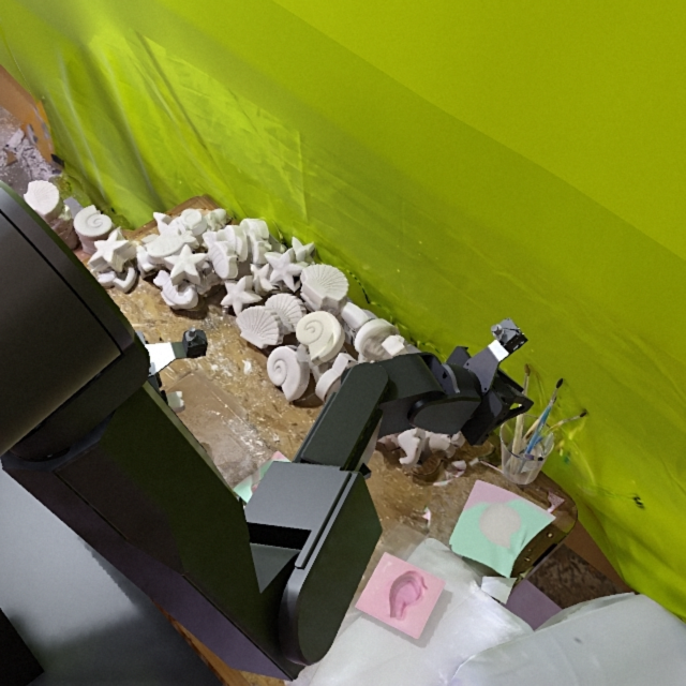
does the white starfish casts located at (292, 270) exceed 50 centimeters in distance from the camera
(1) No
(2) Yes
2
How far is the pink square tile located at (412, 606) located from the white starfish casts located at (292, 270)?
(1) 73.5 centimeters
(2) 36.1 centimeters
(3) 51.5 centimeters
3
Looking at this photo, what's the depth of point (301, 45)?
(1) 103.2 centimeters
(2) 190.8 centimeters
1
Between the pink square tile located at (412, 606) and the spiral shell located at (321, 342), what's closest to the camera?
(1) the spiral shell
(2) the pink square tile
2
